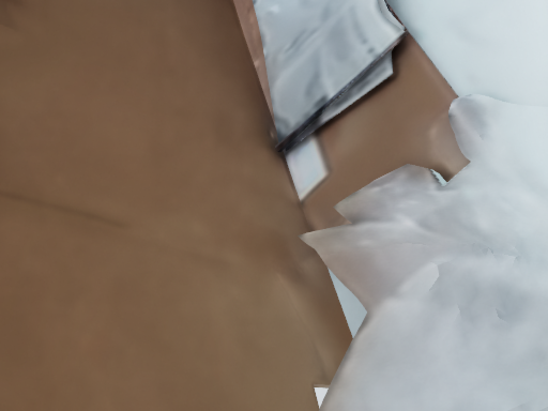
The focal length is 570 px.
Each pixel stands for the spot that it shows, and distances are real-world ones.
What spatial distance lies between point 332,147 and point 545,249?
0.857 ft

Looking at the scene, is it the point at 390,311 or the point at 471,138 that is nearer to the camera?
the point at 390,311

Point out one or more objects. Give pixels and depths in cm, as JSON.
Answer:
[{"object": "crumpled film bags", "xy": [461, 249], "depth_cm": 32.8}, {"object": "folded paper", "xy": [367, 84], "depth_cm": 53.0}]

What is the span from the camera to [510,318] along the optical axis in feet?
1.039

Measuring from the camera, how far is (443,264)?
0.324 metres

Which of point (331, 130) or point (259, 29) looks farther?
point (259, 29)

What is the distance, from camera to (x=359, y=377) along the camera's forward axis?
34.8 cm

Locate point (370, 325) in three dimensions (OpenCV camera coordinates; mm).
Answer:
(59, 74, 352)

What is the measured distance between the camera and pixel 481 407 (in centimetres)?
30.6

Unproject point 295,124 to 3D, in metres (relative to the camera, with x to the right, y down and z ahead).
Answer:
(0.023, -0.084, 0.596)

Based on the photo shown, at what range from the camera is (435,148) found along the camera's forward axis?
46.3 centimetres

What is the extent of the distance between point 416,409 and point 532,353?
0.070m

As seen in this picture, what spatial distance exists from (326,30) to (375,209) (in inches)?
9.92

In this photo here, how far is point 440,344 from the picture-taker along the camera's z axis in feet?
1.074

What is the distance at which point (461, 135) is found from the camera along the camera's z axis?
1.390ft

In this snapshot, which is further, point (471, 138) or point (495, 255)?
point (471, 138)

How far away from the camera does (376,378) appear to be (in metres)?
0.343

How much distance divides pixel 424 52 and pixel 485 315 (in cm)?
25.9
